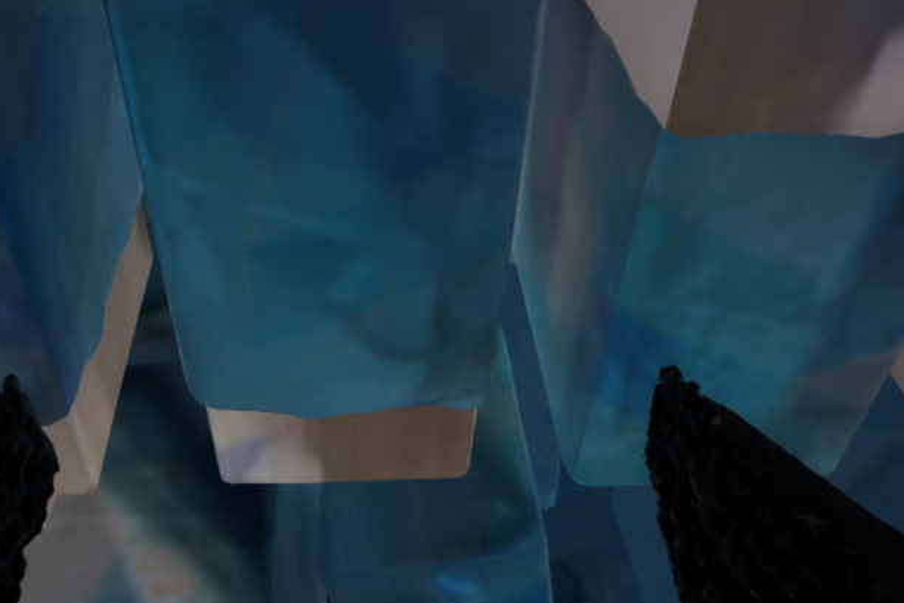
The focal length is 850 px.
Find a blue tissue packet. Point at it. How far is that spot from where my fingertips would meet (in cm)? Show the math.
Where the fingertips would meet: pixel (351, 419), depth ≈ 11.3 cm
Blue tissue packet: pixel (372, 260), depth ≈ 15.8 cm
Ahead = object depth - fingertip depth = 15.8 - 11.3 = 4.5 cm
Right of the fingertips ≈ 0.3 cm
Down from the fingertips ≈ -1.7 cm
Total distance = √(ahead² + right² + down²) = √(4.5² + 0.3² + (-1.7)²) = 4.8 cm
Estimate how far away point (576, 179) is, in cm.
19.3
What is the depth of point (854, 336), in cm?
17.7
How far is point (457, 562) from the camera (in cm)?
23.1
